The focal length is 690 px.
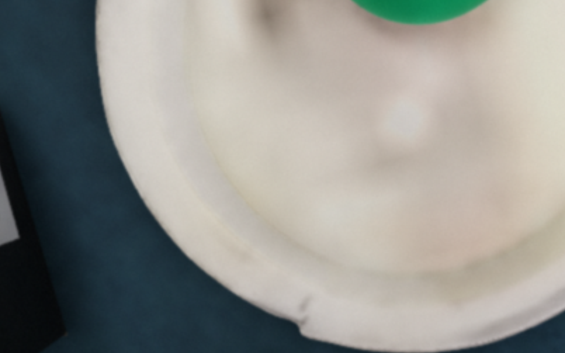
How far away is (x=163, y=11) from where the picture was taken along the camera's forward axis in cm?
23.2

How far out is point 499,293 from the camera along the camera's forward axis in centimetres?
23.4

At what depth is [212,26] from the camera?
0.789 feet

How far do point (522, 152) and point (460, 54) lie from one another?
41 mm

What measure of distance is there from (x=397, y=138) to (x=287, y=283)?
0.063 m

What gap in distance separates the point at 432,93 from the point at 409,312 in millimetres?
76

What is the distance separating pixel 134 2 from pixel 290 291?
109 millimetres

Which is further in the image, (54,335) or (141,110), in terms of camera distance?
(54,335)

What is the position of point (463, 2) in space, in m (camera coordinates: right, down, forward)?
(0.050, -0.048, 0.191)

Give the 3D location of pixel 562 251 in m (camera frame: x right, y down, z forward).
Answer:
(0.095, 0.025, 0.232)

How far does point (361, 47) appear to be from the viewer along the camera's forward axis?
0.781 feet

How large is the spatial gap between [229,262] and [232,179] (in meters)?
0.031

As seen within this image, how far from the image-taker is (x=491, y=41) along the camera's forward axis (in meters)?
0.235

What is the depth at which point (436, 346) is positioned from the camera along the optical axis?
238mm

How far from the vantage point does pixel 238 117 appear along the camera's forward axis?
9.60 inches

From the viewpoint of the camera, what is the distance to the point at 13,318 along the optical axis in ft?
0.754

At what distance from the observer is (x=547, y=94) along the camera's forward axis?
23.6 cm

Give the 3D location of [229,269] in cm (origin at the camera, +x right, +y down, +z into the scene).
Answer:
(-1.8, 3.1, 23.5)

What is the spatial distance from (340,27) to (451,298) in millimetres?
101
